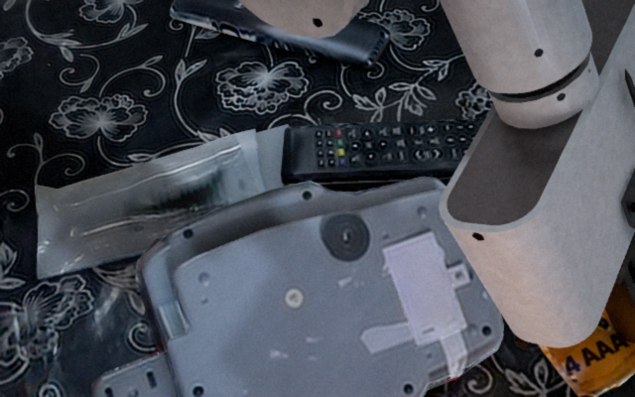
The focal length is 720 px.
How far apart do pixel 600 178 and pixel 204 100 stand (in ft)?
1.075

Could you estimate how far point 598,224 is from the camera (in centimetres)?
32.2

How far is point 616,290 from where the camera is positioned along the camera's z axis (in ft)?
1.304

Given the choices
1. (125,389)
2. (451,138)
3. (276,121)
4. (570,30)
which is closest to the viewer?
(570,30)

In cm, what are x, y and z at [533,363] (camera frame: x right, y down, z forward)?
(13.2, 10.1, 44.1)

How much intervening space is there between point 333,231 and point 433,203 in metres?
0.062

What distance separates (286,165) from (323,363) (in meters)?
0.157

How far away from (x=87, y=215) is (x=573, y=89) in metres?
0.333

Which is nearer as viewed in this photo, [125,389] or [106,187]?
[125,389]

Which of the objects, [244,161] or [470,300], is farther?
[244,161]

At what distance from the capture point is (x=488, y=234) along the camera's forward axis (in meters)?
0.287

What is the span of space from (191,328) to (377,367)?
104mm

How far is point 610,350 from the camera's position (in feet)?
1.426

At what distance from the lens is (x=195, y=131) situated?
0.543 meters

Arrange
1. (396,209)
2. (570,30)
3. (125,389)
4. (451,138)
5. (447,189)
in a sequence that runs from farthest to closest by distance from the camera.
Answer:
(451,138)
(396,209)
(125,389)
(447,189)
(570,30)

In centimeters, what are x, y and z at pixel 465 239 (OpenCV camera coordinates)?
(6.2, 1.7, 29.9)

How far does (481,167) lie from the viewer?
1.030 feet

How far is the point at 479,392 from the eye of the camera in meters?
0.432

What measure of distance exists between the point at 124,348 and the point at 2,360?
0.076 m

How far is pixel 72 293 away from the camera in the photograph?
47.3cm

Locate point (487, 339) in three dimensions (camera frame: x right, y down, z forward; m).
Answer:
(0.098, 0.081, 0.413)

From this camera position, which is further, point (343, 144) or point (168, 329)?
point (343, 144)

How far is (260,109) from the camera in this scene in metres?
0.553
